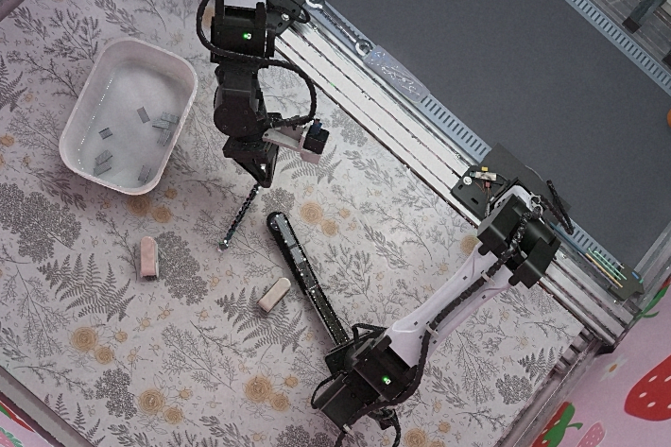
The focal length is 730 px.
The span of the plastic tray at pixel (153, 67) from edge to edge is 0.17 m.
Going straight from the pink mini stapler at pixel (146, 260) to the black stapler at pixel (308, 275) covers 0.26 m.
The picture puts the pink mini stapler at pixel (146, 260) at a depth of 1.18 m.
